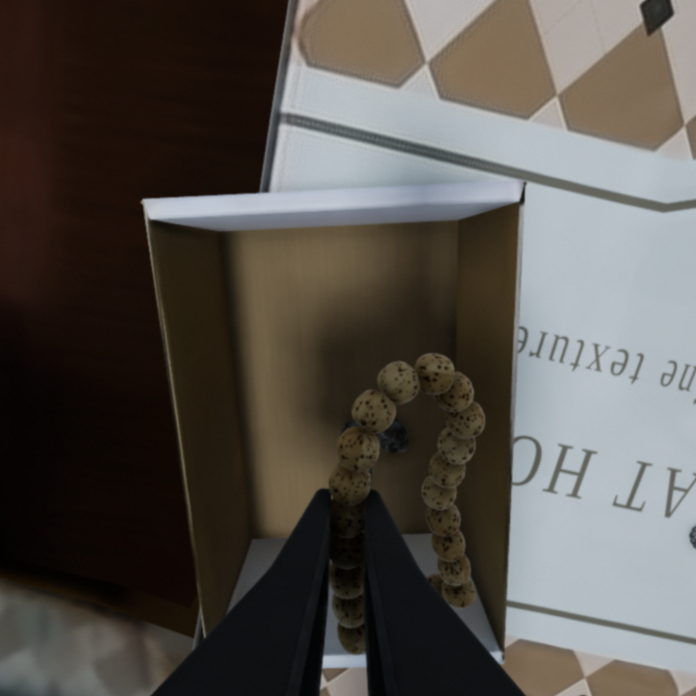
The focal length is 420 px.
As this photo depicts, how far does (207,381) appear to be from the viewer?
178 millimetres

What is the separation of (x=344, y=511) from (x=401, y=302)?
0.129m

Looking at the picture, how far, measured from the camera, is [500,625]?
6.70 inches

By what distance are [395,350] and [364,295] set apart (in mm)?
32

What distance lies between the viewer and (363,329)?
212 mm

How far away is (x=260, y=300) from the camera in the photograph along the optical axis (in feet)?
0.684

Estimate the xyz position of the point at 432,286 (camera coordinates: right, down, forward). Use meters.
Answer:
(0.041, -0.030, 0.207)

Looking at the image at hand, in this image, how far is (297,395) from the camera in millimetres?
220

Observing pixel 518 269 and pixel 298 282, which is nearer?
pixel 518 269

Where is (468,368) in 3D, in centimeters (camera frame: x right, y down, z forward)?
(5.5, 0.9, 19.5)

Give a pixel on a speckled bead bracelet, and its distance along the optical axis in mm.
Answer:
(345, 525), 97 mm

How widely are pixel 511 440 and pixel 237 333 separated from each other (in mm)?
135

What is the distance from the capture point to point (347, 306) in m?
0.209

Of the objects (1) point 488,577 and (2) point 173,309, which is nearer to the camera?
(2) point 173,309

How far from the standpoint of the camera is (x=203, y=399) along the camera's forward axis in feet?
0.568

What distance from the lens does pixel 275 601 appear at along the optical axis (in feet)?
0.206

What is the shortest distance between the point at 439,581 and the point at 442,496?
0.038 m

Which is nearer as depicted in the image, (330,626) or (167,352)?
(167,352)
